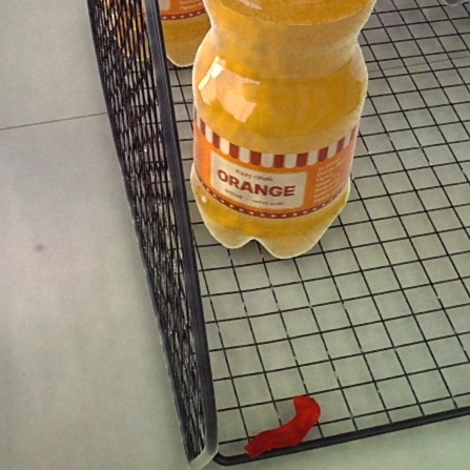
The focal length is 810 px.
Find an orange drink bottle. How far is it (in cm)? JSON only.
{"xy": [291, 158], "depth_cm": 27.4}
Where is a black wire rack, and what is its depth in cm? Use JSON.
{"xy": [204, 391], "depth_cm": 20.0}
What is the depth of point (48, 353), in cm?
30.0
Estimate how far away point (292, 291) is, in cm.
32.2
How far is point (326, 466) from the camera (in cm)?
27.7
